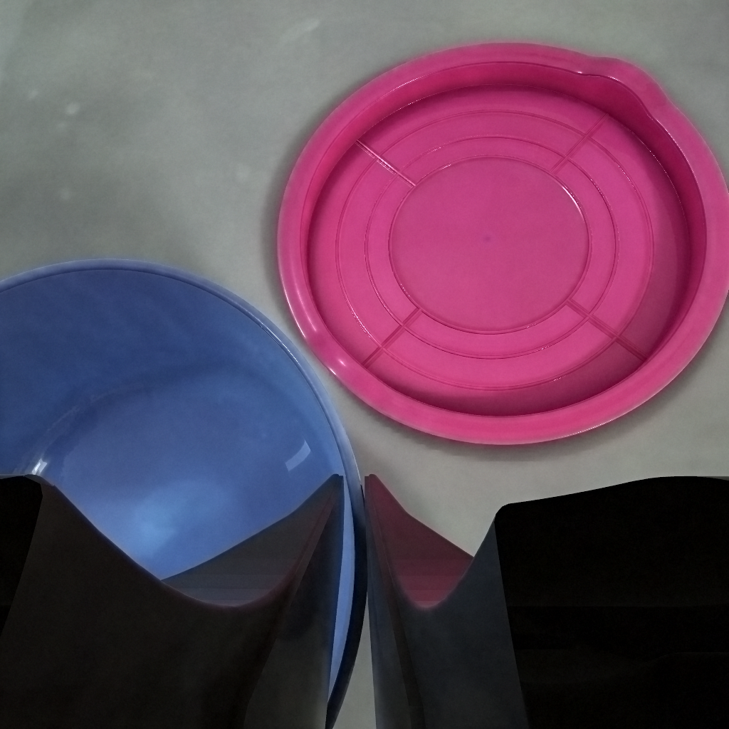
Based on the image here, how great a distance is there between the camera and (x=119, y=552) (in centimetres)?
1.9

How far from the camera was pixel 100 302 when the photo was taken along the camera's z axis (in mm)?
149

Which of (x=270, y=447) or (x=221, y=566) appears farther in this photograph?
(x=270, y=447)

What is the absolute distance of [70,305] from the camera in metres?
0.148

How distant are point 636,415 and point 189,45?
0.930 feet

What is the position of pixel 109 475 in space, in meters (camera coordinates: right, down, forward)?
(-0.094, 0.041, 0.185)

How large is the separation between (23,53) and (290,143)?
0.575ft

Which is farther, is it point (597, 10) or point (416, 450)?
point (597, 10)

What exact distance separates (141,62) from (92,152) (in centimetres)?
5.8

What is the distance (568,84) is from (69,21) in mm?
274

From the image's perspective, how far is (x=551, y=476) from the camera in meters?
0.189

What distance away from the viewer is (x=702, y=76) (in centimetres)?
22.3

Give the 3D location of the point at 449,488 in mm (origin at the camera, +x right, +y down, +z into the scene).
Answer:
(33, 47, 193)

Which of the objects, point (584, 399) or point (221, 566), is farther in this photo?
point (584, 399)

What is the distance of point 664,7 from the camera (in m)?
0.234

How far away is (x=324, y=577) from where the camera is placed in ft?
0.272

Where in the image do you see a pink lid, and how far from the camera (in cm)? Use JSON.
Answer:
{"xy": [479, 291], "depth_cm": 21.0}

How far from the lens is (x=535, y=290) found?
0.207 meters
